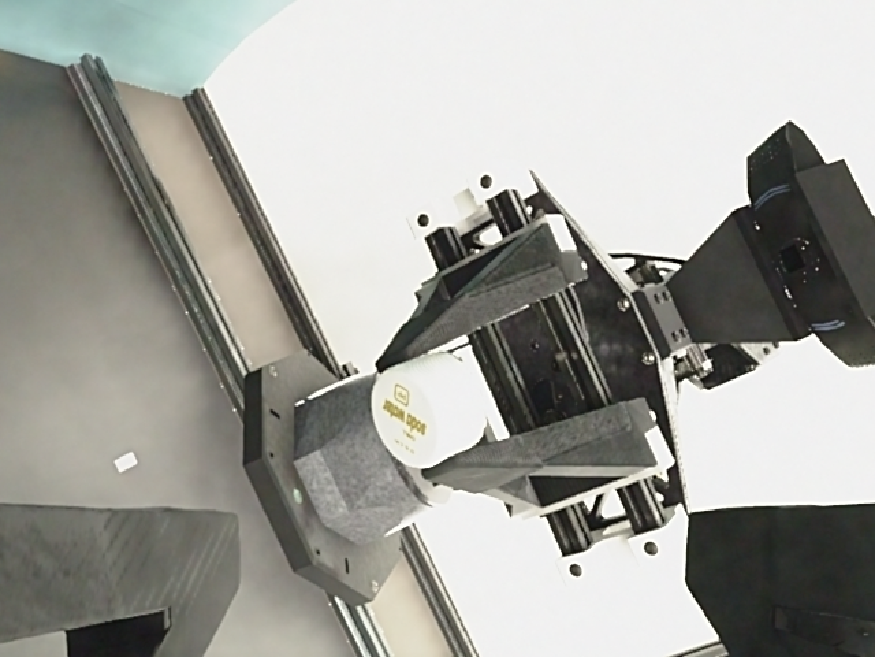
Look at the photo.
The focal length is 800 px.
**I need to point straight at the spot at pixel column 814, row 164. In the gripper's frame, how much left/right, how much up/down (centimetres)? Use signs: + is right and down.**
[13.1, -6.2]

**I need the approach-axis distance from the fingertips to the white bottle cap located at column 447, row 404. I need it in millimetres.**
97

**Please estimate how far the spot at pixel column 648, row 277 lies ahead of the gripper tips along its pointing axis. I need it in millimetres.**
237

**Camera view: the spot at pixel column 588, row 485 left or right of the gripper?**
right

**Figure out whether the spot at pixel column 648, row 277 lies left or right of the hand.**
right

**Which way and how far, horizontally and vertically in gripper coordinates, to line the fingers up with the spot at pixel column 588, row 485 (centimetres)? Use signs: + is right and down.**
[4.7, 4.9]

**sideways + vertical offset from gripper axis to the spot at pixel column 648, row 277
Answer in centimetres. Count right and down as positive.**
[8.7, -1.6]

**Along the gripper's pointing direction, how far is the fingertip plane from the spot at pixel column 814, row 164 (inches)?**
7.1

